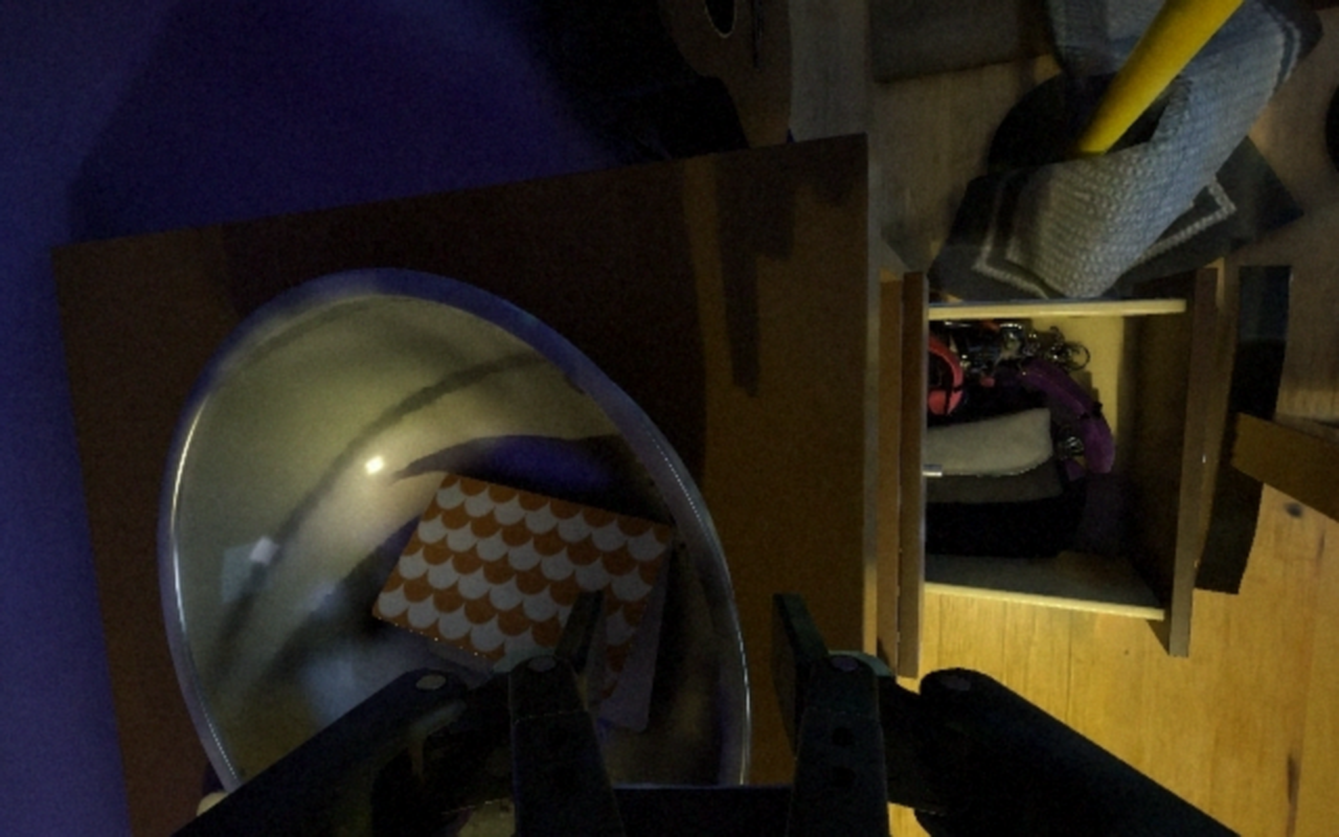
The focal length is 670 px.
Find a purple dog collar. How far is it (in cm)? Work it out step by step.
Position in the image: (1103, 438)
Endpoints: (1029, 334), (1112, 440)
Apparent span = √((1112 - 1029)² + (440 - 334)²) = 135 px
True span ≈ 14.3 cm
Depth = focal length · true span / apparent span = 670 · 14.3 / 135 = 71.0 cm
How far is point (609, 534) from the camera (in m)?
0.215
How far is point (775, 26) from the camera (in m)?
0.990
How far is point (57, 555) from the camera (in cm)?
36.5
